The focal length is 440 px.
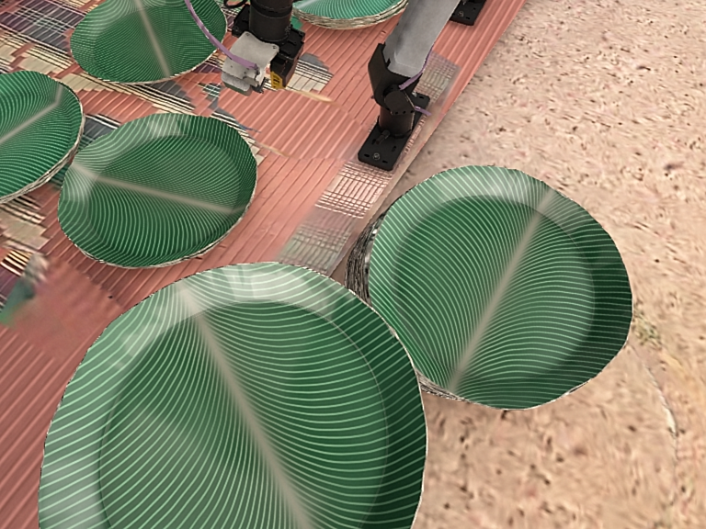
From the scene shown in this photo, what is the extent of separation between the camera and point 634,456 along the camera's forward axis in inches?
22.16

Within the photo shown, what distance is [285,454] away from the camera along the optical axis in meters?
0.387

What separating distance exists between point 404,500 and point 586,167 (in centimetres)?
68.3

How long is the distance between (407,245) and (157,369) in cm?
33.8

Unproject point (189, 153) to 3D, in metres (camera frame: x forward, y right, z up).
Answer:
(0.787, -0.293, 0.199)

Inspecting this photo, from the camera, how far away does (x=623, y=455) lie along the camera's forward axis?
56.4 cm

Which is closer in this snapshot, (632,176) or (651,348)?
(651,348)

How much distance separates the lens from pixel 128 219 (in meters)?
0.719

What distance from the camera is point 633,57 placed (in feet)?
3.063

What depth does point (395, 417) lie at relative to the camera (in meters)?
0.399

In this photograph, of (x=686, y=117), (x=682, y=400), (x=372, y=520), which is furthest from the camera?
(x=686, y=117)

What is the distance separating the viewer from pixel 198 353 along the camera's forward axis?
429 millimetres

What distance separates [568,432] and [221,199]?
62.5 cm

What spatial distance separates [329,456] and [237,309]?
0.172 m

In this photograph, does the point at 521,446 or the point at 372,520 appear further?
the point at 521,446

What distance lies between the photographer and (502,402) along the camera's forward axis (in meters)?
0.483

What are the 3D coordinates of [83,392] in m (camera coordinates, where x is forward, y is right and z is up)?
(0.391, -0.241, -0.114)
